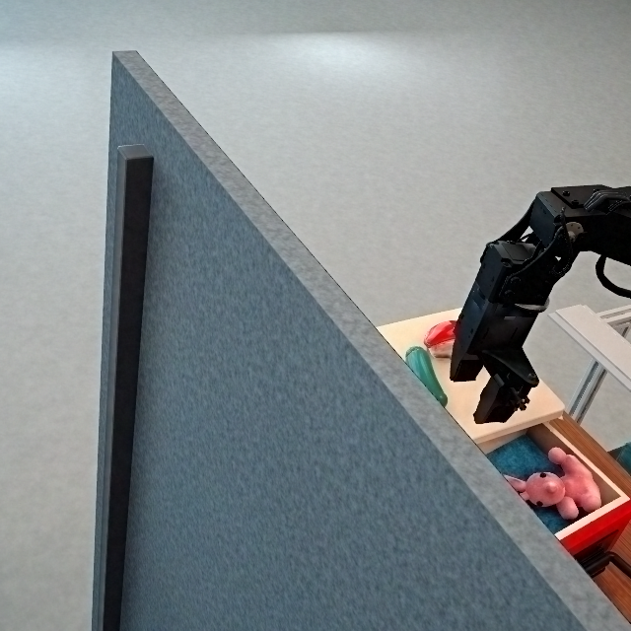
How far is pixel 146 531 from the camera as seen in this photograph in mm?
853

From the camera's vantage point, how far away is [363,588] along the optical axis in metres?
0.483

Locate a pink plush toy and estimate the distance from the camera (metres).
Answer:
(549, 488), 0.685 metres

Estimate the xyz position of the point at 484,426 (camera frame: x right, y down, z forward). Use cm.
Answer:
(14.1, 9.2, 70.9)

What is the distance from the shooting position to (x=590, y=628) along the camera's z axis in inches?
13.13

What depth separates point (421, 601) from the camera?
433mm

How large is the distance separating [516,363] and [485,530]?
0.256 meters

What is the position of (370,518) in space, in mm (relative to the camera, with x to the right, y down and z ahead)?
(30, 110, 462)

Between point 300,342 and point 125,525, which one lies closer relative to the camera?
point 300,342

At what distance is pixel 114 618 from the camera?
3.318 ft

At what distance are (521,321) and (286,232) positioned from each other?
0.197 metres

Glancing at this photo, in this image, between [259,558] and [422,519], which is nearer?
[422,519]

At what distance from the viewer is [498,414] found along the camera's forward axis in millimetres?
654

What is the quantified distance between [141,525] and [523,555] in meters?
0.582

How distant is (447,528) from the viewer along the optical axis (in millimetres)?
402

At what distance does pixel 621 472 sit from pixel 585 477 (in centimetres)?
16.4

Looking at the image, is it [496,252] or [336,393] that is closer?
[336,393]

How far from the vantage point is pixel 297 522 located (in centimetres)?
54.3
